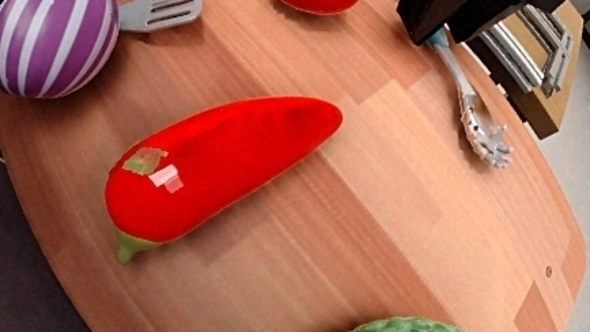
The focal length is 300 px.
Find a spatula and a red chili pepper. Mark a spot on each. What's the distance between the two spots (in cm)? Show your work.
Spatula: pixel (140, 17), depth ≈ 11.3 cm
Red chili pepper: pixel (214, 174), depth ≈ 7.7 cm
Offset in the image plane ≈ 8.1 cm
Depth offset = 11.3 - 7.7 = 3.6 cm
Straight-line distance = √(offset in the image plane² + depth offset²) = √(8.1² + 3.6²) = 8.9 cm
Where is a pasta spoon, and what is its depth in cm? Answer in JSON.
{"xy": [476, 109], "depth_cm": 13.5}
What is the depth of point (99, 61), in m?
0.09
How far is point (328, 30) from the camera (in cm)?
13.8
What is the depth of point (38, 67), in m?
0.07
